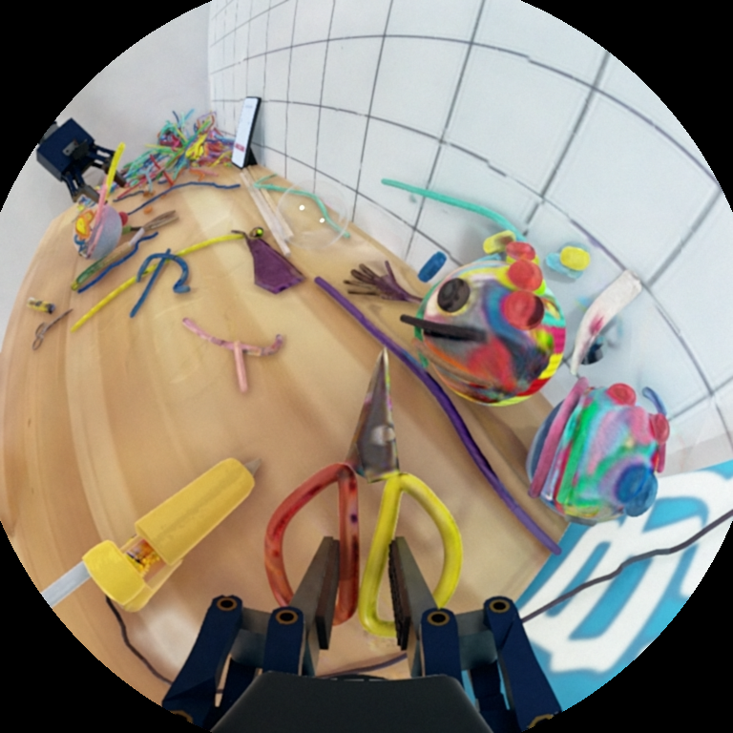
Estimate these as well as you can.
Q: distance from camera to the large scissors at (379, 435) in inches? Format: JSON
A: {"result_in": 5.5}
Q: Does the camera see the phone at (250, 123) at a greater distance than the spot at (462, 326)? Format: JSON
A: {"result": true}
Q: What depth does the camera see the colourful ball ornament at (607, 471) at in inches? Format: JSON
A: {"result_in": 4.0}
